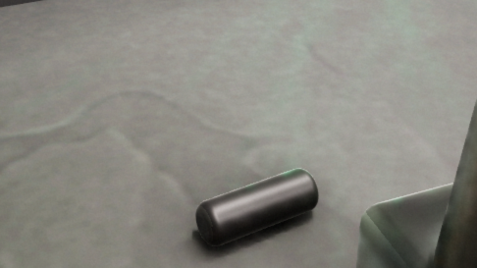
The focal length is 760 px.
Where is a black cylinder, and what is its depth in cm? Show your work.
Pixel: (245, 218)
Edge pixels: (198, 228), (316, 185)
Size in the image = sqrt((316 - 198)^2 + (228 - 185)^2) = 126 px
Actual size: about 2.5 cm
Depth = focal length * actual size / size in the image = 760 * 2.5 / 126 = 15.1 cm
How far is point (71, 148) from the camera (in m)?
0.176
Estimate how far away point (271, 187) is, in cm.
15.0
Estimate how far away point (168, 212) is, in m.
0.157
